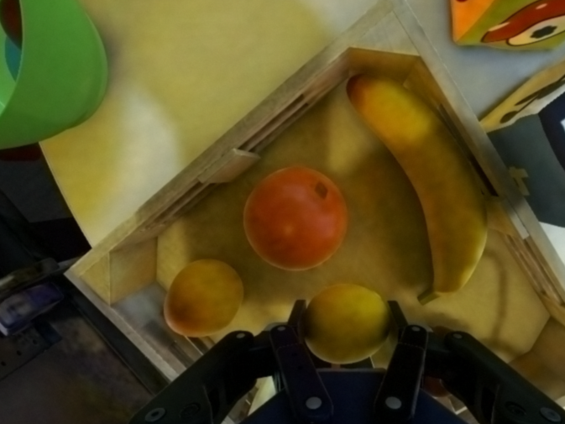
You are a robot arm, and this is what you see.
Determine whether the yellow banana @ [411, 123] is located at a distance greater than 8.4in from the camera.
=> no
Determine whether pixel [23, 342] is located at a distance greater than 20in from the camera.
=> no
Determine whether the yellow orange peach @ [190, 313] is located at a distance greater than 4.4in from the camera.
=> yes
Determine whether pixel [532, 233] is located at a distance greater than 3.5in from the camera.
=> yes
Determine whether the round orange-red fruit @ [285, 222] is located at a distance greater than 20in from the camera.
=> no
